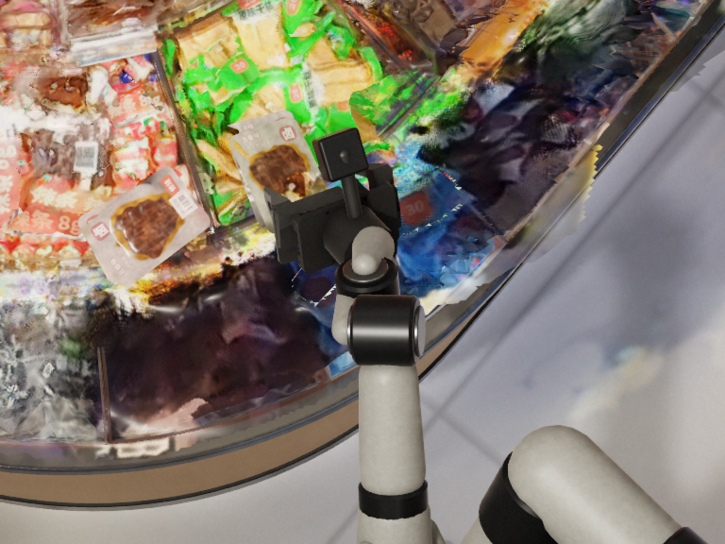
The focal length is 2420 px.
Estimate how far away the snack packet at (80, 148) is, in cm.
248.4
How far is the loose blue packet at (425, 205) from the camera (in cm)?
285.0
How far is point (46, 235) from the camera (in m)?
2.442
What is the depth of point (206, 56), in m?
2.469
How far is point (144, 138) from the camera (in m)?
2.442
